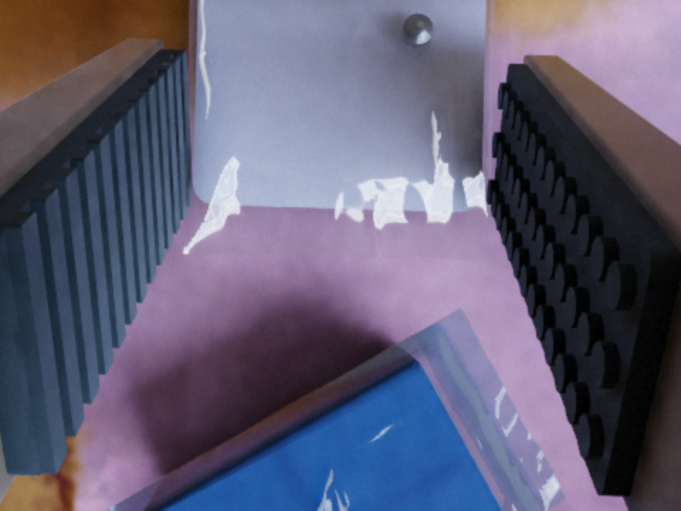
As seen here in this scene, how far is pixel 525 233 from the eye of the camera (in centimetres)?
8.5

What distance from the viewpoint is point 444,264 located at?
0.408 feet

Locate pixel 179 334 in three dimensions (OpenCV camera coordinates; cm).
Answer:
(-2.3, 1.1, 12.2)

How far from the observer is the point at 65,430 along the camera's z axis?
6.2 centimetres

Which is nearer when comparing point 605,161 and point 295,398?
point 605,161

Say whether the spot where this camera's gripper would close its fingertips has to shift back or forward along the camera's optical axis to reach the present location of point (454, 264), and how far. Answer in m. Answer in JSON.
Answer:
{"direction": "forward", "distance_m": 0.022}

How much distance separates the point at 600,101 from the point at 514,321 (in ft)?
0.168

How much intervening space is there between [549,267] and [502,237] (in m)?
0.022

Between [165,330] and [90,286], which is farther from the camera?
[165,330]

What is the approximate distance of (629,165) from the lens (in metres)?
0.062

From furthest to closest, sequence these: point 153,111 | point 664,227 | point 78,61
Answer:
point 78,61 > point 153,111 > point 664,227

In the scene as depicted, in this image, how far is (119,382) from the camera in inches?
4.78

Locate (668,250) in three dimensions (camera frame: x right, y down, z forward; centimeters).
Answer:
(2.0, 0.0, 5.1)

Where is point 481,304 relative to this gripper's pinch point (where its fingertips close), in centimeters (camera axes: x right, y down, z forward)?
(2.1, 2.2, 2.2)

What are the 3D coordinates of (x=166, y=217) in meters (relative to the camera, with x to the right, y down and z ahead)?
(-0.019, -0.004, 0.091)

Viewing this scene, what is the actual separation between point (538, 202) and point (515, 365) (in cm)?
5.0

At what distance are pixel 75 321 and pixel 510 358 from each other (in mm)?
77

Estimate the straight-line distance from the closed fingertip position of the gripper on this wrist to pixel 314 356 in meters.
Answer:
0.036

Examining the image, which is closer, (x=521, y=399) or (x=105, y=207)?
(x=105, y=207)

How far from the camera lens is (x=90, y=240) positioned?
0.065 m

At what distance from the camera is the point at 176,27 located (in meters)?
0.122

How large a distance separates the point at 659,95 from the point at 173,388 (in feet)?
0.279

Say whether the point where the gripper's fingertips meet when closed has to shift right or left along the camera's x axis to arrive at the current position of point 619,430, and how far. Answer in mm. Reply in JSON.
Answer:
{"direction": "right", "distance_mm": 18}

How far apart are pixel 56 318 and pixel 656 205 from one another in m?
0.042

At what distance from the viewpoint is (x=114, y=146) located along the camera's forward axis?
7.0 centimetres

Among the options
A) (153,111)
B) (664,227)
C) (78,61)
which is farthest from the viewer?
(78,61)

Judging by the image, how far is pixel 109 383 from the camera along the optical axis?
121 mm
